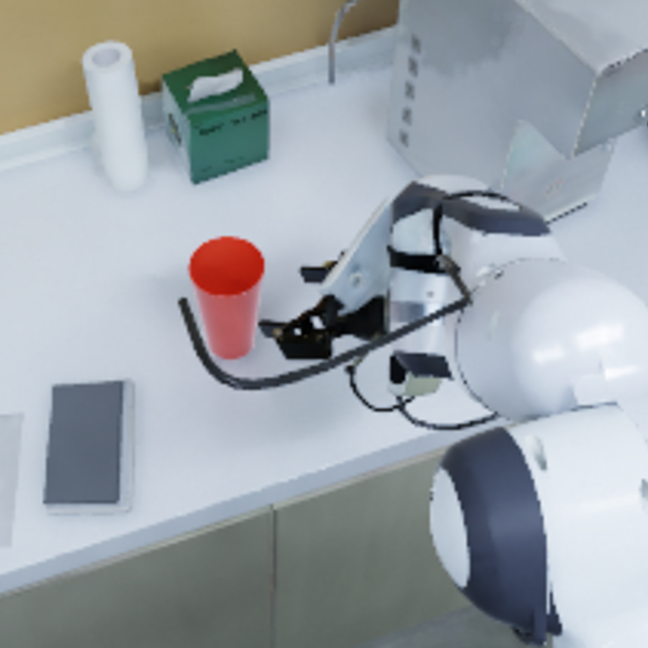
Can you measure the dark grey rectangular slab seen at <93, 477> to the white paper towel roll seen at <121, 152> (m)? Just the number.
0.46

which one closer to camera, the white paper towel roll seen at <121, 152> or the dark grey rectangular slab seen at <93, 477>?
dark grey rectangular slab

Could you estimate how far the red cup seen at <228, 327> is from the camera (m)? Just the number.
1.33

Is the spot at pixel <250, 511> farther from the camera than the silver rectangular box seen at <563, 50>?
Yes.

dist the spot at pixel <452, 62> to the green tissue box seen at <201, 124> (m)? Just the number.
0.33

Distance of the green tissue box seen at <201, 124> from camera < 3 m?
Yes.

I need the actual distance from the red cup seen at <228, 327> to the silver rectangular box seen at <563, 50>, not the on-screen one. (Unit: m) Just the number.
0.47

